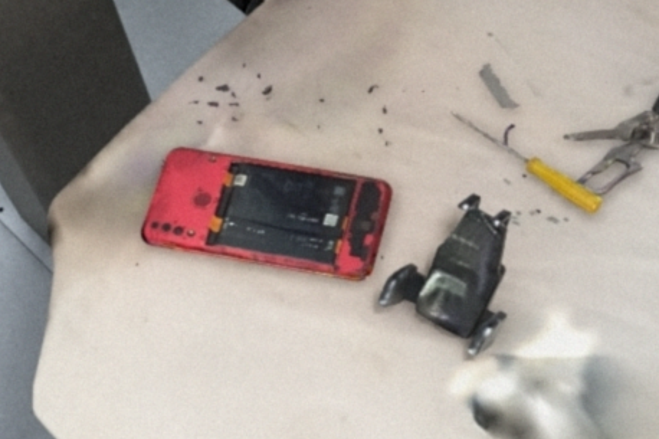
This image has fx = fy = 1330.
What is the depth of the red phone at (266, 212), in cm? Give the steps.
Actual span: about 16.6 cm
Edges: (154, 194), (382, 232)
Span in the image = sqrt((382 - 154)^2 + (232 - 194)^2) = 231 px
Depth = focal length * actual span / span in the image = 1330 * 16.6 / 231 = 95.6 cm
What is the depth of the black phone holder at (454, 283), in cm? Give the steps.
Actual span: about 8.2 cm
Edges: (433, 323), (491, 216)
Span in the image = sqrt((491 - 433)^2 + (323 - 216)^2) = 122 px
Depth = focal length * actual span / span in the image = 1330 * 8.2 / 122 = 89.4 cm
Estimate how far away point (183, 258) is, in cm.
92.3
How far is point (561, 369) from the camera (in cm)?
85.3
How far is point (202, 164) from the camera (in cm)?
94.6
